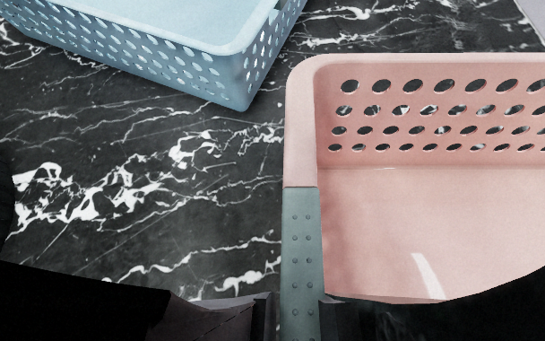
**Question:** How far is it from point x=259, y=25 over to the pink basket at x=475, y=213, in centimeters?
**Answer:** Approx. 18.3 centimeters.

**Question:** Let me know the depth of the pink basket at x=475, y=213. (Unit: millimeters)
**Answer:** Approx. 152 millimeters.

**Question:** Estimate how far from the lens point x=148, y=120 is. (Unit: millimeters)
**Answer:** Approx. 248 millimeters.

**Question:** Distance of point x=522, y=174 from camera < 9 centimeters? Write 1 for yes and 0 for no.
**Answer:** 0

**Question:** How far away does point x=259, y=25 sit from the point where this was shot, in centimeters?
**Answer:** Approx. 16.9 centimeters.

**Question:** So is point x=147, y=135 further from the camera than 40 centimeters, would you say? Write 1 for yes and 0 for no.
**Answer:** 0

